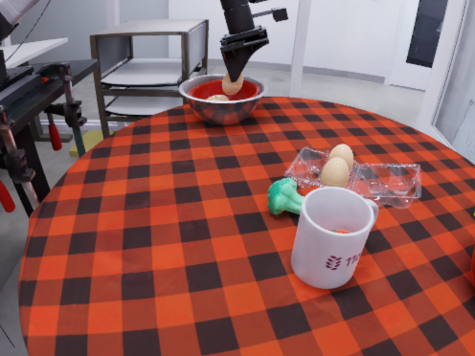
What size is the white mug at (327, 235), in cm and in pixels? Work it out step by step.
Actual size ≈ 12.2 cm
Edges: (307, 284), (348, 189)
Size in the image = √((348 − 307)² + (284 − 189)²) = 103 px
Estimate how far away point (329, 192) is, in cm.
37.6
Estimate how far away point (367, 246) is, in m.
0.432
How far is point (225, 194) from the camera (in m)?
0.494
